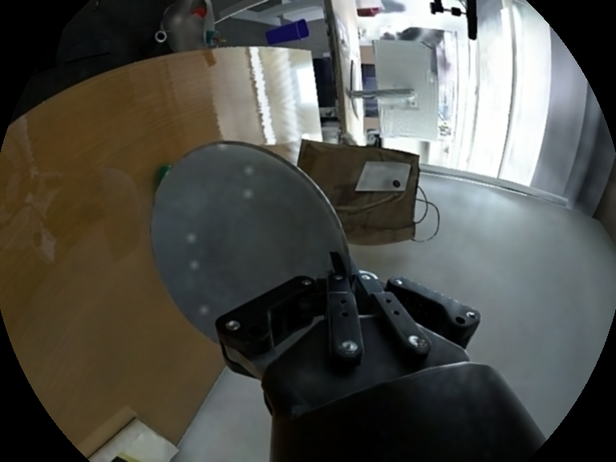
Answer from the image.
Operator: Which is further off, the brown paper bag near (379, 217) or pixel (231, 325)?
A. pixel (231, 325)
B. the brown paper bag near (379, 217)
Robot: B
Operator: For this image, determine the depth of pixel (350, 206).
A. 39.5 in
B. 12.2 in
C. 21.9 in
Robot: C
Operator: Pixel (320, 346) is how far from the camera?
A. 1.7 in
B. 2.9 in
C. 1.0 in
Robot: B
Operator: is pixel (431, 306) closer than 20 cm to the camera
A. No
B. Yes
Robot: B
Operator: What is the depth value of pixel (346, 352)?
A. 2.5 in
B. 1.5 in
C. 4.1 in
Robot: A
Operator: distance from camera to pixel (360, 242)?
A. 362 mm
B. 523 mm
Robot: B
